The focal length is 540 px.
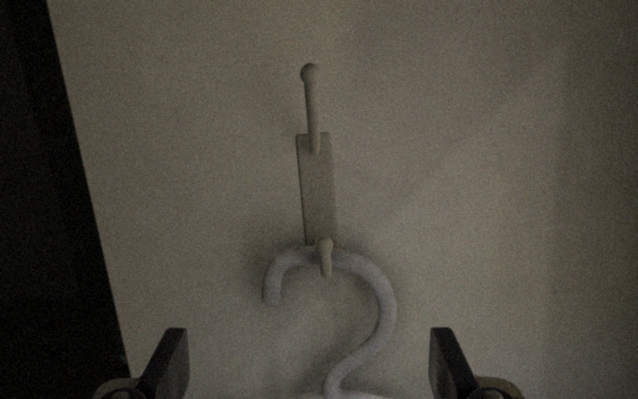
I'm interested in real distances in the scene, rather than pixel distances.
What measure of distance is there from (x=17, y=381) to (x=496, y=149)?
1.53 m

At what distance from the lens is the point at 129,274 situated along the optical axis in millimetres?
285

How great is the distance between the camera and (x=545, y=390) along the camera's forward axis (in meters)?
0.32

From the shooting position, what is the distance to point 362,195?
0.911ft

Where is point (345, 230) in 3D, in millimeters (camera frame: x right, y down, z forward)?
(14, 16, 283)

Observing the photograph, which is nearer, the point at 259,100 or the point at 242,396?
the point at 259,100

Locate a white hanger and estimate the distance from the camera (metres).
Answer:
(356, 356), 0.278 metres

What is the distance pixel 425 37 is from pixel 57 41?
0.564 feet

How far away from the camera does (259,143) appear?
26.7cm

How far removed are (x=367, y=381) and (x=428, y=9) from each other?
20.6cm

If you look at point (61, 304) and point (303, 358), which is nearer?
point (303, 358)

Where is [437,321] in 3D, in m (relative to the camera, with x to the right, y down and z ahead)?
(0.067, 0.069, 0.302)

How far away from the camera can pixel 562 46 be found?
0.26 metres

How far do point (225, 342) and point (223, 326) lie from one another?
0.035 feet

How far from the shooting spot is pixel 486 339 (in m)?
0.31

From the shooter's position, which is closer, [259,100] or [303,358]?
[259,100]

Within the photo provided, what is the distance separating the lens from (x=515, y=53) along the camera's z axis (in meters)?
0.26

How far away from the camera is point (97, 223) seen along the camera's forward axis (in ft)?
0.90
